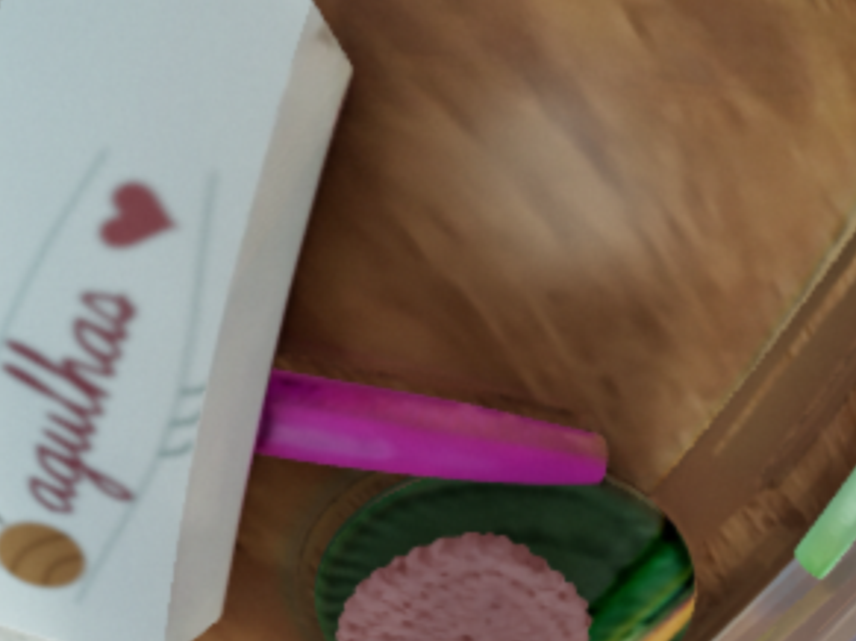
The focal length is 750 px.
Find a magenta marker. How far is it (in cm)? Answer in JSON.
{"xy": [395, 433], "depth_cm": 12.2}
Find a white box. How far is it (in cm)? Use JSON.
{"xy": [154, 95], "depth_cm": 8.3}
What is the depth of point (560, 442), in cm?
12.6
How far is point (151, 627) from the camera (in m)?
0.10
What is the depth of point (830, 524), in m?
0.12
